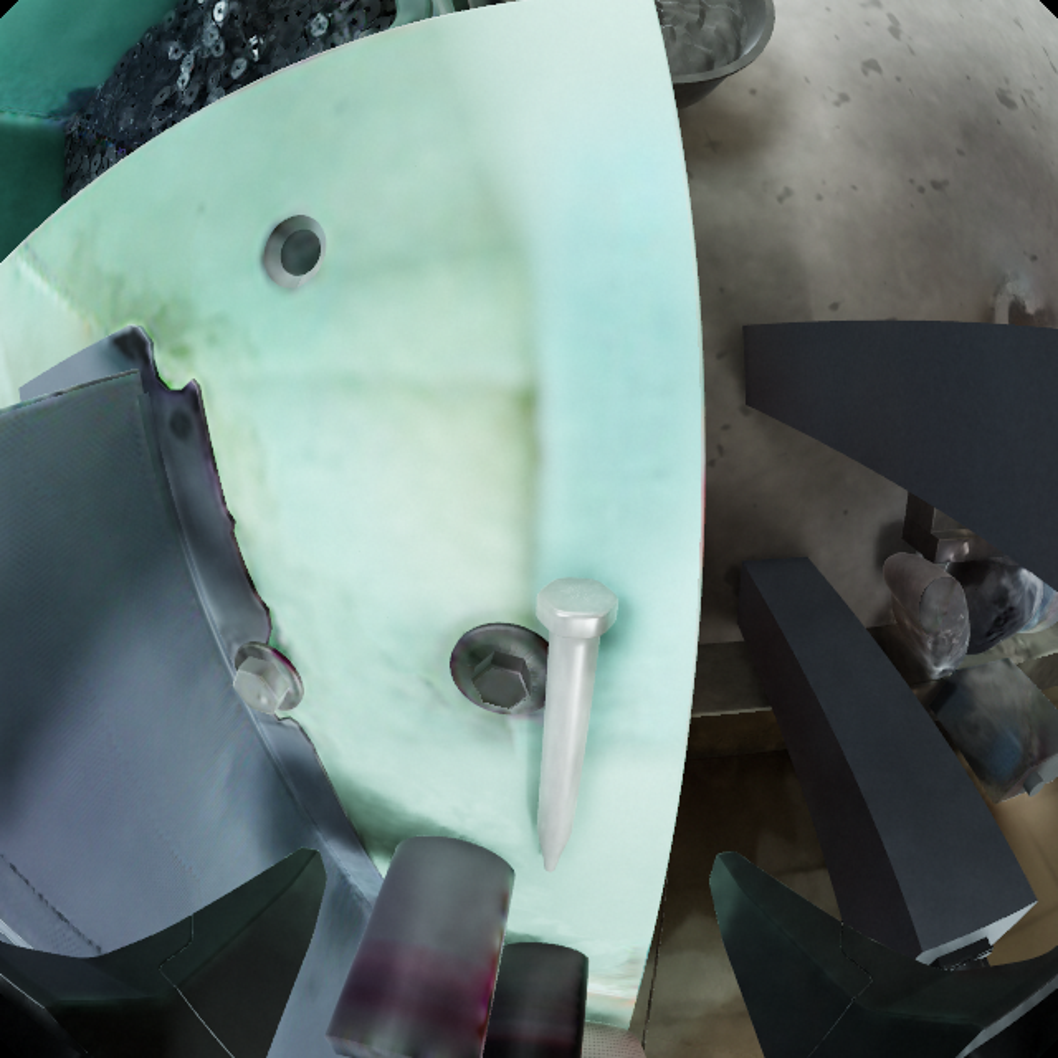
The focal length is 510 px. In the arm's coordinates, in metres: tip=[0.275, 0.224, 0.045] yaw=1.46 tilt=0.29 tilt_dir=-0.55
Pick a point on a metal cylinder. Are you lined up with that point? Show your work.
Metal cylinder: at (386, 996)
Going straight down, the gripper lands at: (544, 717)
Offset right in the picture ≈ -0.039 m
Offset up in the picture ≈ -0.071 m
Picture right, in the arm's axes = (cos(yaw), sin(yaw)) = (cos(1.46), sin(1.46)) = (0.111, 0.994)
Picture up, in the arm's axes = (-sin(yaw), cos(yaw)) = (-0.994, 0.111)
Move = offset right × picture right + offset up × picture up = -0.039 × (0.111, 0.994) + (-0.071) × (-0.994, 0.111) = (0.066, -0.047) m
New position = tip + move = (0.275, 0.224) + (0.066, -0.047) = (0.341, 0.177) m
Length of the move = √(0.066² + (-0.047)²) = 0.081 m
Lined up (within 0.02 m)? 0.081 ≥ 0.02, so no
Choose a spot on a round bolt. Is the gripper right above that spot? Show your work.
Round bolt: at (493, 680)
Going straight down, the gripper lands at: (544, 717)
Offset right in the picture ≈ -0.012 m
Offset up in the picture ≈ 0.020 m
Picture right, in the arm's axes = (cos(yaw), sin(yaw)) = (cos(1.46), sin(1.46)) = (0.111, 0.994)
Picture up, in the arm's axes = (-sin(yaw), cos(yaw)) = (-0.994, 0.111)
Move = offset right × picture right + offset up × picture up = -0.012 × (0.111, 0.994) + 0.020 × (-0.994, 0.111) = (-0.021, -0.010) m
New position = tip + move = (0.275, 0.224) + (-0.021, -0.010) = (0.254, 0.214) m
Length of the move = √((-0.021)² + (-0.010)²) = 0.023 m
Lined up (within 0.02 m)? 0.023 ≥ 0.02, so no
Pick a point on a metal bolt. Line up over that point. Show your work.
Metal bolt: at (268, 685)
Going straight down, the gripper lands at: (544, 717)
Offset right in the picture ≈ -0.085 m
Offset up in the picture ≈ 0.007 m
Picture right, in the arm's axes = (cos(yaw), sin(yaw)) = (cos(1.46), sin(1.46)) = (0.111, 0.994)
Picture up, in the arm's axes = (-sin(yaw), cos(yaw)) = (-0.994, 0.111)
Move = offset right × picture right + offset up × picture up = -0.085 × (0.111, 0.994) + 0.007 × (-0.994, 0.111) = (-0.016, -0.084) m
New position = tip + move = (0.275, 0.224) + (-0.016, -0.084) = (0.259, 0.140) m
Length of the move = √((-0.016)² + (-0.084)²) = 0.086 m
Lined up to begin with (within 0.02 m)? 0.086 ≥ 0.02, so no
